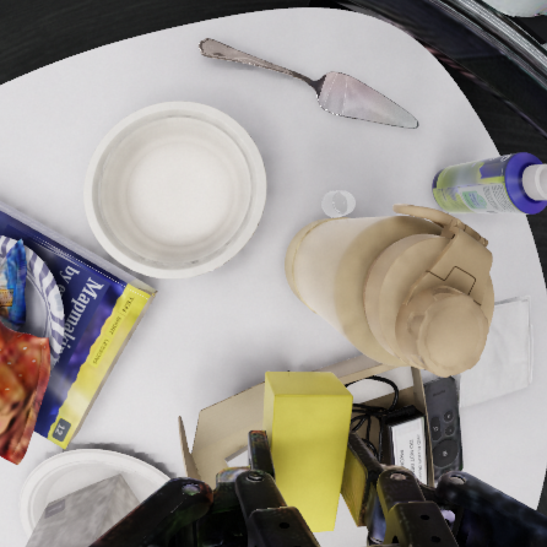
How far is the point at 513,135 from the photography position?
1.267 m

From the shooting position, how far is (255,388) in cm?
37.1

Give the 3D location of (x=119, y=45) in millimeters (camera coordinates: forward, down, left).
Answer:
(395, -244, 146)

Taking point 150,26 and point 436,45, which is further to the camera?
point 150,26

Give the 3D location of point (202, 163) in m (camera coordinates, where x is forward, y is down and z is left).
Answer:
(0.416, -0.109, 0.065)

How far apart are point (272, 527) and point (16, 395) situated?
0.312m

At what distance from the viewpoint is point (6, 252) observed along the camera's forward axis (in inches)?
12.93

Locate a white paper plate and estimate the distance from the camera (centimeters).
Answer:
[45, 475], 40.6 centimeters

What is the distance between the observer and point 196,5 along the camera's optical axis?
1.120 m

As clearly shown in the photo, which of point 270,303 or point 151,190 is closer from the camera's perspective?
point 151,190

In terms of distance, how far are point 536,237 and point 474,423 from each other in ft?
3.589

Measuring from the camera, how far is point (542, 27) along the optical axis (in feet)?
1.287

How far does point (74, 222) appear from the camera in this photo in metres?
0.407

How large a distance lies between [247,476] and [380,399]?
380 mm

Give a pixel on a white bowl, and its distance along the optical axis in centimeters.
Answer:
(183, 215), 41.9 centimeters

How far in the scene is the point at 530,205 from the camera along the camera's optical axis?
0.315 meters

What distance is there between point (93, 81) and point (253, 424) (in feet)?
1.239

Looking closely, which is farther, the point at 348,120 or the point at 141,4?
the point at 141,4

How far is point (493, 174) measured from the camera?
0.331 m
